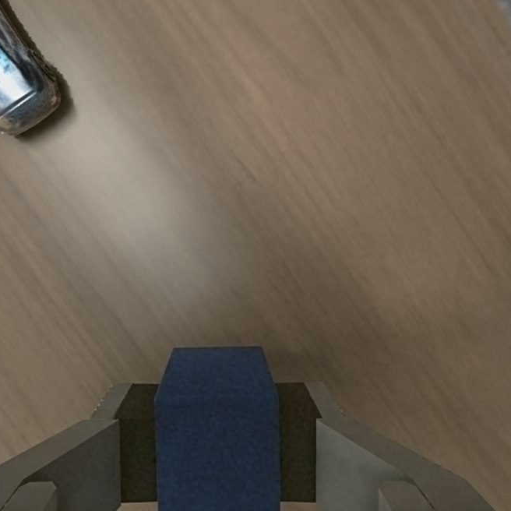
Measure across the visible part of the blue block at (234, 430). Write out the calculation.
Actual size ≈ 2.5 cm
Endpoints: (155, 432), (278, 430)
Apparent size = √((278 - 155)² + (432 - 430)²) = 123 px
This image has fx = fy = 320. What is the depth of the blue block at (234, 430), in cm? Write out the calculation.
Depth = focal length × actual size / apparent size = 320 × 2.5 / 123 = 6.5 cm
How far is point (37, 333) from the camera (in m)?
0.141
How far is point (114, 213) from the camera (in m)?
0.139
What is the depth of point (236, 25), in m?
0.135
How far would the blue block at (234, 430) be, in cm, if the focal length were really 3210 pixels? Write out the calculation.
Depth = focal length × actual size / apparent size = 3210 × 2.5 / 123 = 65.2 cm
